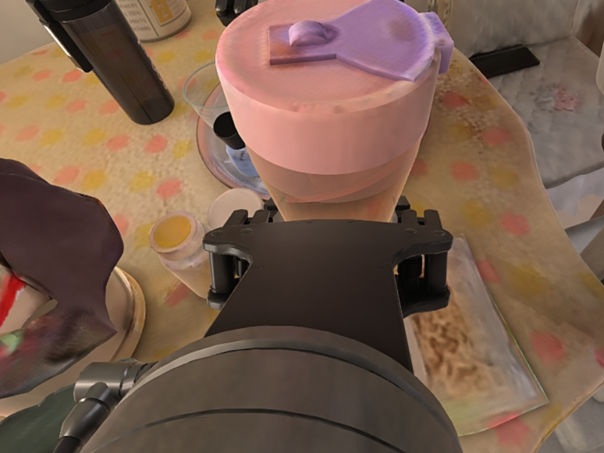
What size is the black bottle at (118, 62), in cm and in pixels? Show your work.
True span ≈ 16.2 cm
Edge pixels: (90, 16), (155, 123)
Apparent span = √((155 - 90)² + (123 - 16)²) = 125 px
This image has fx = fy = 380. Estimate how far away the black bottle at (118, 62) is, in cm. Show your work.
Depth = focal length × true span / apparent span = 380 × 16.2 / 125 = 49.2 cm
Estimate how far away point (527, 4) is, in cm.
97.3
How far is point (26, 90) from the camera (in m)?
0.65
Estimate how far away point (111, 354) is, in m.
0.35
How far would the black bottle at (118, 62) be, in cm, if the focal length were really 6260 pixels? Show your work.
Depth = focal length × true span / apparent span = 6260 × 16.2 / 125 = 811.3 cm
